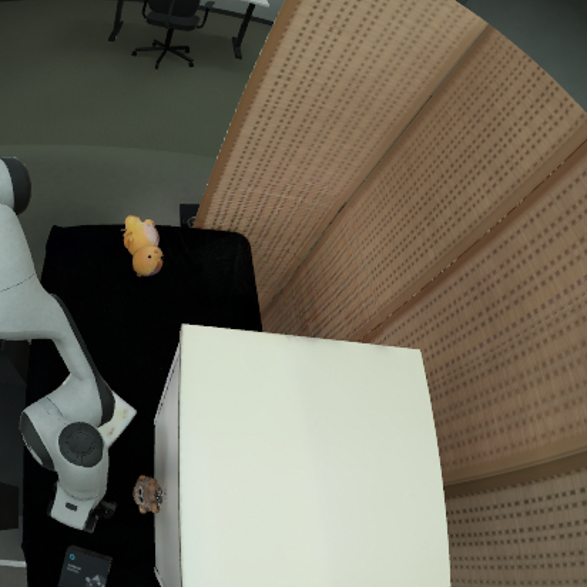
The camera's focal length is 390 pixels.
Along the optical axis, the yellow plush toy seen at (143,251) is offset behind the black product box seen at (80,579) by 51 centimetres.
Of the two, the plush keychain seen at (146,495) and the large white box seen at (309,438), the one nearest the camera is the large white box.
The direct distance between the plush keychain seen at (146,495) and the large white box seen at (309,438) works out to 36 centimetres.
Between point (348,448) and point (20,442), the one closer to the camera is point (348,448).
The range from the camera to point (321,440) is 48 centimetres.
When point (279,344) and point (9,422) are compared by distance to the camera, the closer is point (279,344).
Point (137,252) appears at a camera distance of 110 centimetres.
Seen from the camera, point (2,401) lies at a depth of 120 centimetres.
